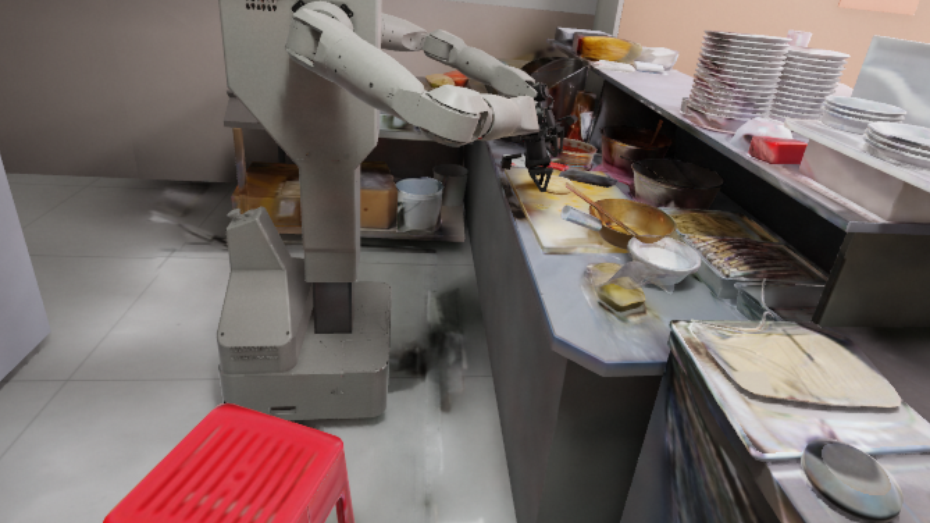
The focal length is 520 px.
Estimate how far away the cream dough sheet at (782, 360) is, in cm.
77.4
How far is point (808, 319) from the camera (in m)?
1.124
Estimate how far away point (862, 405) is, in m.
0.732
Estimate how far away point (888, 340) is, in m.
0.936
